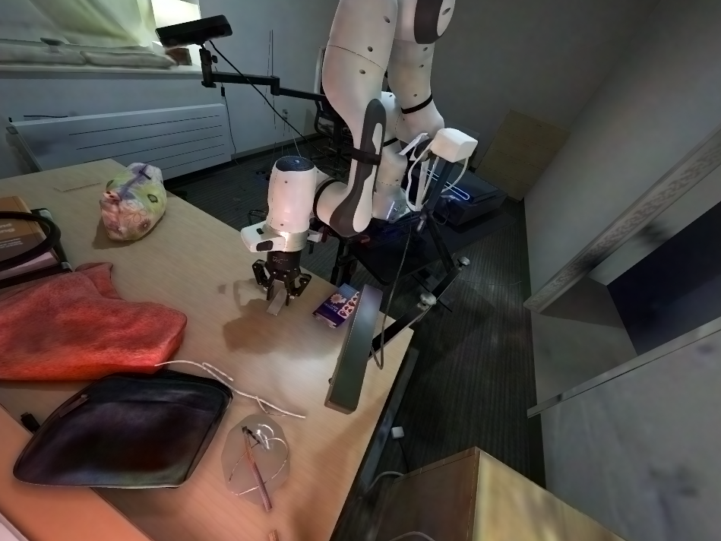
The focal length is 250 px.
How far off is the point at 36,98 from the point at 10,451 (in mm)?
1877

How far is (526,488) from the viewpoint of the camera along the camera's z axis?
0.546 metres

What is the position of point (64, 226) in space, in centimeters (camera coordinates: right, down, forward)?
(-77.0, -11.8, 69.3)

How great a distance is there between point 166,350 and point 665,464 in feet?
4.558

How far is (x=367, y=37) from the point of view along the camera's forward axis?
38.7 cm

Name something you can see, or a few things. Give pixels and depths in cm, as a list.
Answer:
- long pale roll (45, 56): 129.6 cm
- translucent flat disc (264, 448): 45.6 cm
- red towel (108, 339): 47.6 cm
- floral pouch (129, 190): 68.0 cm
- black pouch (82, 432): 39.0 cm
- black computer (472, 190): 113.6 cm

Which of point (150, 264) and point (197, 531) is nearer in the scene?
point (197, 531)

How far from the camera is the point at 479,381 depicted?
1.482m

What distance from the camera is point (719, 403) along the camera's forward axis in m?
0.685

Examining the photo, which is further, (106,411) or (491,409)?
(491,409)

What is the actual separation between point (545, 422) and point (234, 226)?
2.290 meters

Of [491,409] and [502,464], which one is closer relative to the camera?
[502,464]

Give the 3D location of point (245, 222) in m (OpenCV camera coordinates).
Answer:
(-0.880, -0.388, 1.994)

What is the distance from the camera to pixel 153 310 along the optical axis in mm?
534

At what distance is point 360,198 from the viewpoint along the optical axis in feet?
1.606

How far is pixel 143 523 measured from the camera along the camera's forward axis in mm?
380

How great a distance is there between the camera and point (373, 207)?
927 millimetres

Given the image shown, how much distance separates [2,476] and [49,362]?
151mm
